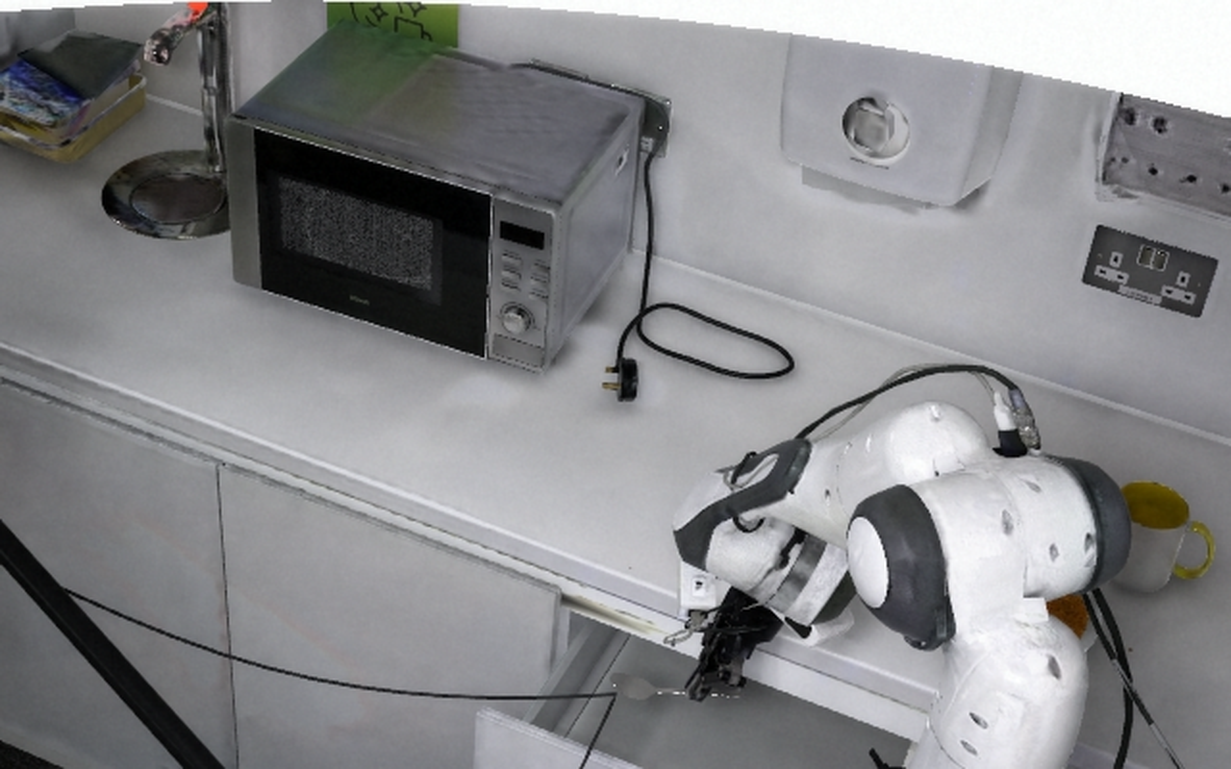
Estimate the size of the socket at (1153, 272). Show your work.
Actual span ≈ 14.6 cm
Edge pixels: (1088, 253), (1209, 289)
Span in pixels = √((1209 - 1088)² + (289 - 253)²) = 126 px
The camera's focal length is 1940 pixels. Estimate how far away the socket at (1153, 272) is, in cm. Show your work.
Distance = focal length · actual span / span in pixels = 1940 · 14.6 / 126 = 224.8 cm
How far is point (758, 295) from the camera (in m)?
2.575
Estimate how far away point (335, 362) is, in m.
2.397
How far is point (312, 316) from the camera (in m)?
2.467
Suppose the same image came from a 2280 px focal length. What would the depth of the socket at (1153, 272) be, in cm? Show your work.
Distance = focal length · actual span / span in pixels = 2280 · 14.6 / 126 = 264.2 cm
